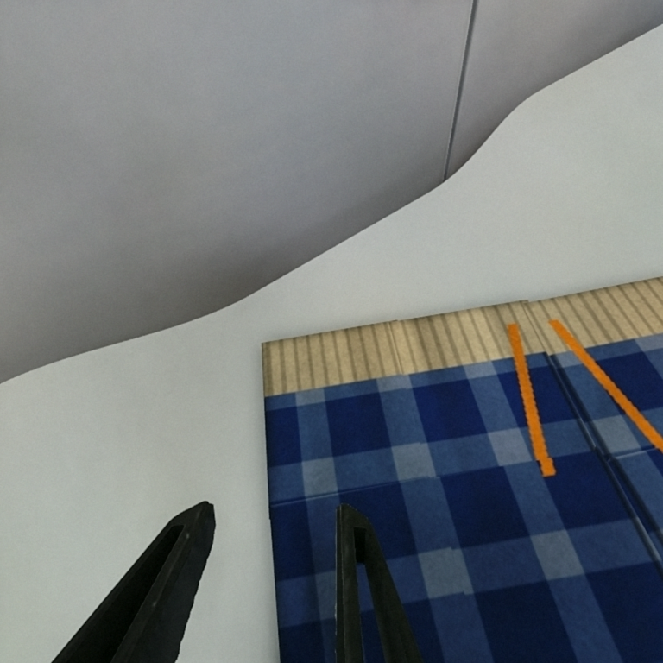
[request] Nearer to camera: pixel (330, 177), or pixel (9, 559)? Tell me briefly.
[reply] Pixel (9, 559) is nearer.
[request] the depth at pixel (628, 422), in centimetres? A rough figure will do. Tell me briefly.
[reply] Roughly 16 cm from the viewpoint.
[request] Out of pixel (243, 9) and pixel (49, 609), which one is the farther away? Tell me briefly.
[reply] Pixel (243, 9) is further.
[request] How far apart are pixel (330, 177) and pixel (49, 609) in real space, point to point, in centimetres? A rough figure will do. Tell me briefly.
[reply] The distance is about 29 cm.
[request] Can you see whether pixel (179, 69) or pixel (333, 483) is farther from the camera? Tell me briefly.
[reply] Pixel (179, 69) is deeper.
